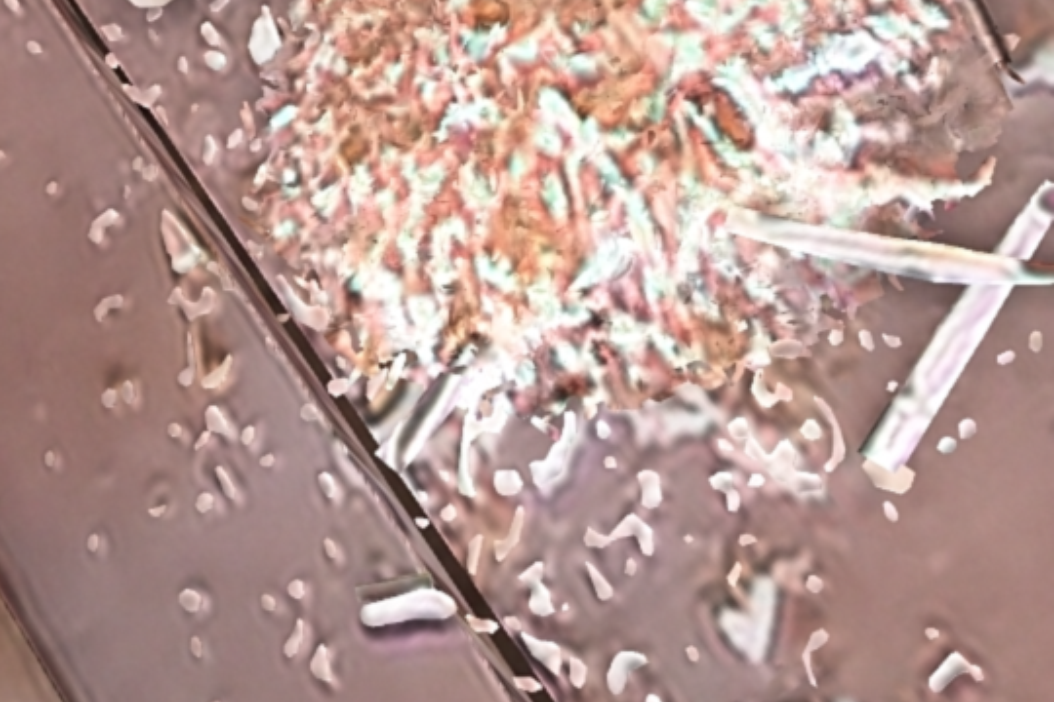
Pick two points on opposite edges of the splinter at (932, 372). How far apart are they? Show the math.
Physical span ≈ 4.8 cm
Endpoints: (877, 463), (986, 284)
Apparent span = √((986 − 877)² + (463 − 284)²) = 210 px
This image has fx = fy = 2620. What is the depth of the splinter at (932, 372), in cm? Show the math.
Distance from the camera = focal length × physical span / apparent span = 2620 × 4.8 / 210 = 59.9 cm
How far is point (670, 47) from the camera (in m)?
0.616
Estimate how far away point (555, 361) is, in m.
0.622
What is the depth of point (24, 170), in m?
0.671
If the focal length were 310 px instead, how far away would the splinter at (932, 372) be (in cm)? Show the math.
Distance from the camera = focal length × physical span / apparent span = 310 × 4.8 / 210 = 7.1 cm
